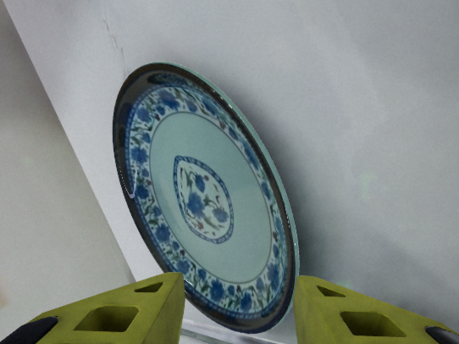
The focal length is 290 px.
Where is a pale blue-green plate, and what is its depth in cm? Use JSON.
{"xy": [246, 258], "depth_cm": 15.7}
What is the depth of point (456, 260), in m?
0.09
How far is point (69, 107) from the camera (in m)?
0.30
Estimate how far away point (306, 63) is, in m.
0.10
